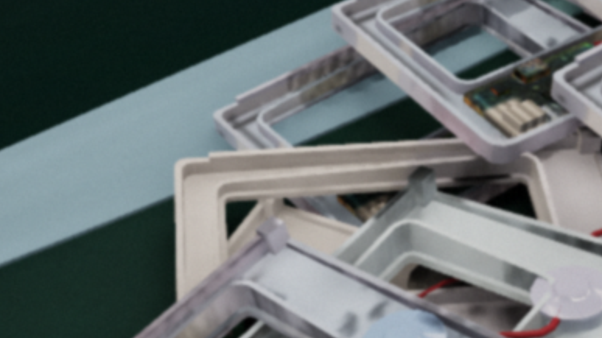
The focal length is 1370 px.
Ranking the spot at column 248, row 254 and the spot at column 8, row 142 by depth, the farther comes out as the spot at column 8, row 142.
In camera coordinates, the spot at column 245, row 268 has a depth of twenty-seven centimetres.
Seen from the camera, the spot at column 308, row 323 lies at a depth of twenty-five centimetres.
The camera is separated from the spot at column 257, row 243 by twenty-seven centimetres.
Depth-wise, of the spot at column 458, row 267 and the spot at column 3, row 58, the nearer is the spot at column 458, row 267.
The spot at column 308, row 323 lies at a distance from the spot at column 257, row 243 of about three centimetres.
